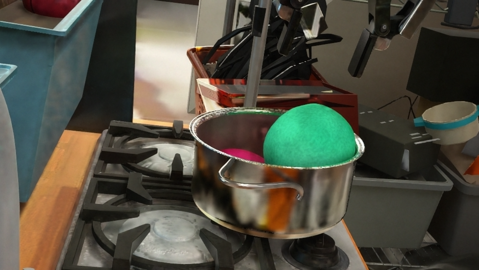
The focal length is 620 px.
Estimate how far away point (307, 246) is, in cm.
43.9
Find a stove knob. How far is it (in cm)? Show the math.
Position in the image: (322, 254)
Endpoints: (292, 257), (337, 247)
Size in the image = √((337 − 292)² + (257 − 247)²) = 46 px
Physical size ≈ 3.5 cm
Distance = focal length × physical size / size in the image = 620 × 3.5 / 46 = 47.2 cm
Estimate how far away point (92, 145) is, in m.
0.64
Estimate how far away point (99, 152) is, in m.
0.58
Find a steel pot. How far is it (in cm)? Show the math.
Position in the image: (305, 198)
Endpoints: (193, 150), (349, 196)
Size in the image = √((349 − 193)² + (196 − 150)²) = 163 px
Physical size ≈ 11.4 cm
Distance = focal length × physical size / size in the image = 620 × 11.4 / 163 = 43.4 cm
